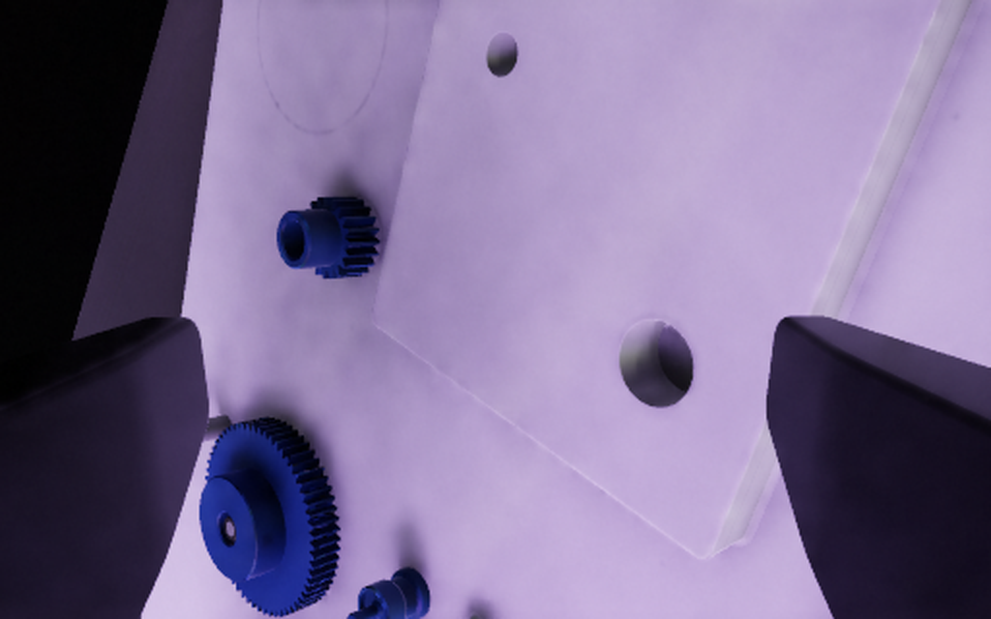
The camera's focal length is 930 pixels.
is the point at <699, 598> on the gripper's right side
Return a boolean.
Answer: True
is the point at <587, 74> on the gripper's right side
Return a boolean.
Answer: True
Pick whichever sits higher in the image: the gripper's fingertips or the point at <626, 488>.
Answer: The gripper's fingertips are higher in the image.
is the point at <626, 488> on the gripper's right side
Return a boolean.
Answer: True
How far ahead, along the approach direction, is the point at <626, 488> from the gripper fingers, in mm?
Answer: I'd say 82mm.
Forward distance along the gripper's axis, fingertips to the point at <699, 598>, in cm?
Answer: Roughly 8.0cm.
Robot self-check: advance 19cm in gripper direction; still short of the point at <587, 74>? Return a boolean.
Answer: False
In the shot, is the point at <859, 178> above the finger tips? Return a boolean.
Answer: True.
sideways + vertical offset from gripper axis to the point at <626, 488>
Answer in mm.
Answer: Move the gripper 27mm to the right and 65mm down.
